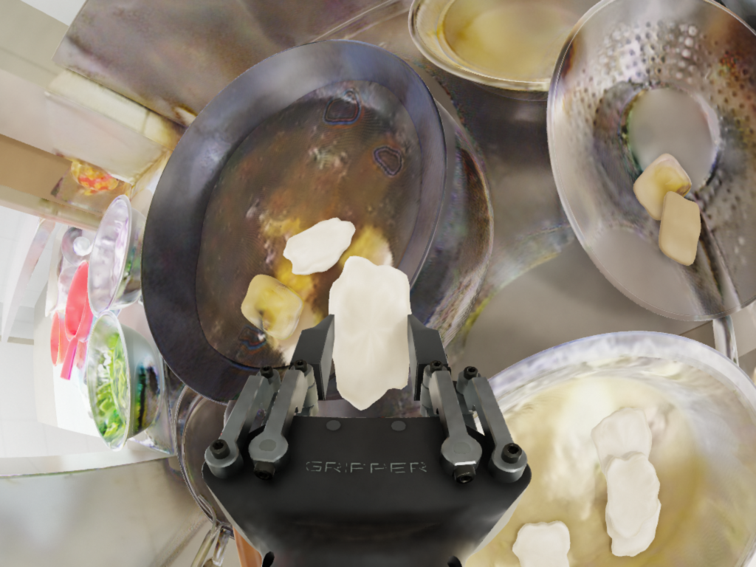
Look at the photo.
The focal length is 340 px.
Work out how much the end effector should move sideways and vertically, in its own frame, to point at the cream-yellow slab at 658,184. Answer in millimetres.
right by 300; up by 84

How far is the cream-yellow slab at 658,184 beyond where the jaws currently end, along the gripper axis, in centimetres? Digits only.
11.7

